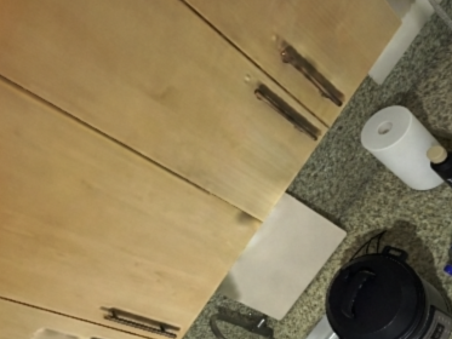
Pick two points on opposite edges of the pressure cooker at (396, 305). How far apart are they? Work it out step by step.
True span: about 30.7 cm
Opposite edges: (333, 330), (438, 289)
Apparent span = sqrt((438 - 333)^2 + (330 - 289)^2) = 113 px
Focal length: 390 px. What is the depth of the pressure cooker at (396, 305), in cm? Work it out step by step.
Depth = focal length * true span / apparent span = 390 * 30.7 / 113 = 106.0 cm
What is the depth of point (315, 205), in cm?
143.2
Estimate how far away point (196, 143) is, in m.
0.825
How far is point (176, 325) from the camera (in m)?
1.034
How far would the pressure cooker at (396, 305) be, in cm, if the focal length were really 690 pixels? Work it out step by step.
Depth = focal length * true span / apparent span = 690 * 30.7 / 113 = 187.5 cm
